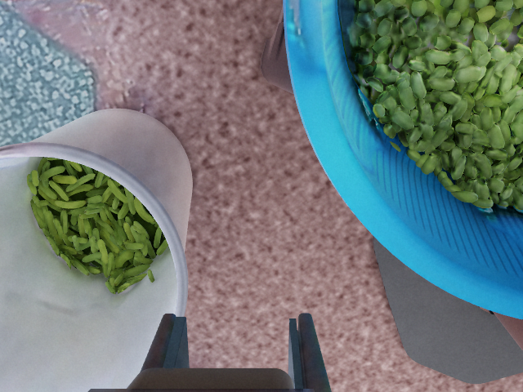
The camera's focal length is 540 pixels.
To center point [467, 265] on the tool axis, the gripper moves 14.2 cm right and 6.9 cm down.
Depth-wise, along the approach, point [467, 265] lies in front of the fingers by 17.8 cm.
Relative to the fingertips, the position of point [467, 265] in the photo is higher.
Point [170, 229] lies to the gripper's left.
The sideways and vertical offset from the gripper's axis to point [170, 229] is 8.7 cm left and 13.5 cm down.
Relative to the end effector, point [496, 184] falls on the right.
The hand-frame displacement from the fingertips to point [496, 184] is 19.4 cm right, 4.6 cm down and 26.7 cm forward.
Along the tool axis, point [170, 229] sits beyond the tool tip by 37.5 cm.
